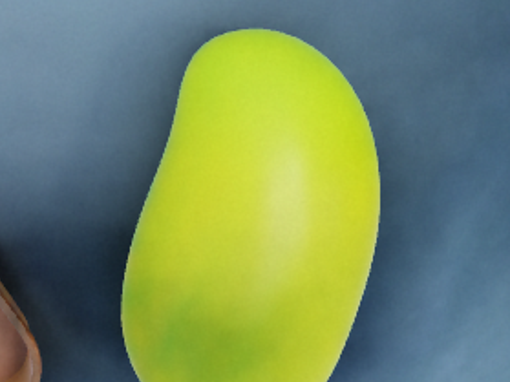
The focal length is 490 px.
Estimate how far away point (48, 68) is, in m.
0.120
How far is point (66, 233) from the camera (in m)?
0.142
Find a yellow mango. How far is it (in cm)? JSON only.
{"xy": [258, 145], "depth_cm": 9.5}
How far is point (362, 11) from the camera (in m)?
0.131
